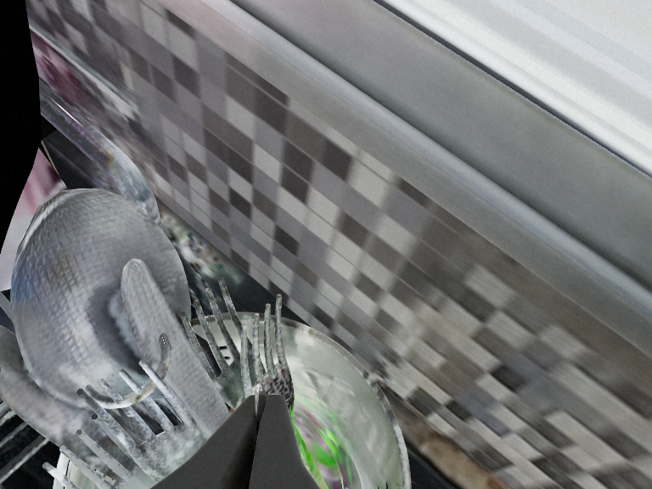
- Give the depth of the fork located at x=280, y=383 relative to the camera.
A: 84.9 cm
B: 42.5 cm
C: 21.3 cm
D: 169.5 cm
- C
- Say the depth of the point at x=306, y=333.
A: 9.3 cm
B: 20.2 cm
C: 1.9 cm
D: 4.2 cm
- B
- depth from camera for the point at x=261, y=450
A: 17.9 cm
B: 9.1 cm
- B
